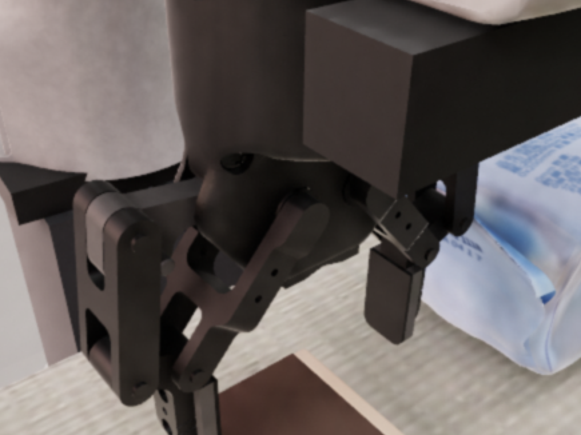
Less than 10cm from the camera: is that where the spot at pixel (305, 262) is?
no
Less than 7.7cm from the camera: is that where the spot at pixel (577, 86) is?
no
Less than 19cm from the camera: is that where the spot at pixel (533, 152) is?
no
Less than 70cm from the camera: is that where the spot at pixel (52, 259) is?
yes
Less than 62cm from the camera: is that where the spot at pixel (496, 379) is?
yes
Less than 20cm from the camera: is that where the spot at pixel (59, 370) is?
no
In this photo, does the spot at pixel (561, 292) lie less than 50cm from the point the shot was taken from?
yes
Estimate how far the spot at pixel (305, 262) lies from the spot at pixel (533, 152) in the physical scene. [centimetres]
about 14.0cm
